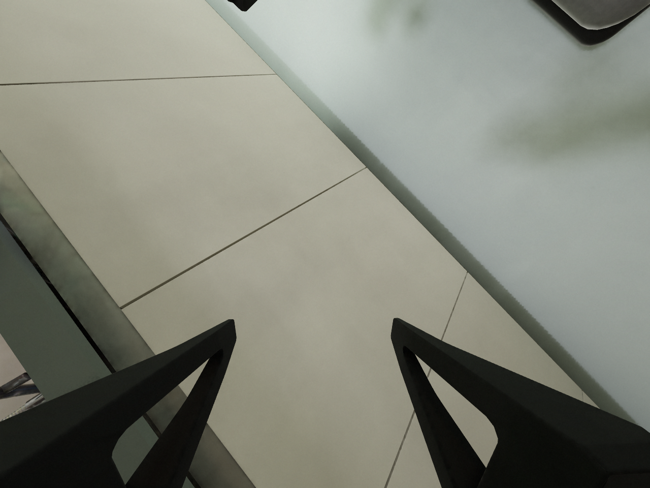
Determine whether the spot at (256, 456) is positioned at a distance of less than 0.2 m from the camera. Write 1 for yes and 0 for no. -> 0
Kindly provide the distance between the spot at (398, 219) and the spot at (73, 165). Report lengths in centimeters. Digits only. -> 75.3
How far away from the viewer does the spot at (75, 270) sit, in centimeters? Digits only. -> 28.6
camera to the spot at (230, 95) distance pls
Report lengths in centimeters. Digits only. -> 57.2
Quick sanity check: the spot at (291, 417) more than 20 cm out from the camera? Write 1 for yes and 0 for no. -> 1
